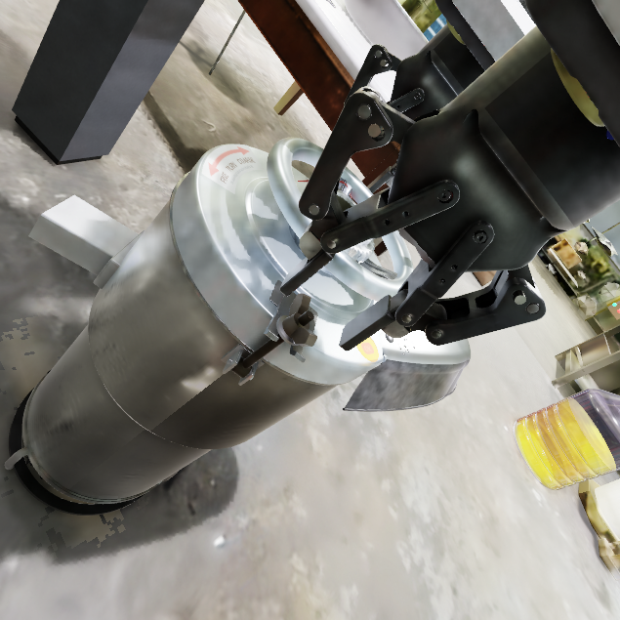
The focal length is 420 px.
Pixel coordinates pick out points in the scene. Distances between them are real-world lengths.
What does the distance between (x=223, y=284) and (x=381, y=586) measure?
0.739 meters

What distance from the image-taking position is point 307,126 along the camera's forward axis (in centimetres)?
188.1

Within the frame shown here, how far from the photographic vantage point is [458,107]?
6.28 inches

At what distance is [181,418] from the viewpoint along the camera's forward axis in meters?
0.340

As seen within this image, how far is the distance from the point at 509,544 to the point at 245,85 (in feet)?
5.873

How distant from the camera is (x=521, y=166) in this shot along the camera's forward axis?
14.3 cm

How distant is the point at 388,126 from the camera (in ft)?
0.545

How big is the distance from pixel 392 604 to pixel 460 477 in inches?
18.99

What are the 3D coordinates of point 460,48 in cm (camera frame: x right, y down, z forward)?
(11.8, -20.6, 31.5)

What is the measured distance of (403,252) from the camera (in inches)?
14.13

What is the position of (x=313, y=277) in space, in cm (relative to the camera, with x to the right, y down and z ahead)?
(0.3, -2.4, 31.2)

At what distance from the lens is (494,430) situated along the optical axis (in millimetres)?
1499

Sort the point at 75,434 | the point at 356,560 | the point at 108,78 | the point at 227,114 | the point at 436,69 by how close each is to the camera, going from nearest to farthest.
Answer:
the point at 436,69 → the point at 75,434 → the point at 108,78 → the point at 356,560 → the point at 227,114

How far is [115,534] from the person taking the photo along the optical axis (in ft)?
1.729

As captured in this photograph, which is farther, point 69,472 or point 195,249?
point 69,472

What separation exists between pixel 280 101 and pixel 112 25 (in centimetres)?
116.0

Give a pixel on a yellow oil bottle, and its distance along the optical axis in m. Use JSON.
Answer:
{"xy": [584, 428], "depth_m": 1.402}

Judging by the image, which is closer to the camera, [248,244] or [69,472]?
[248,244]
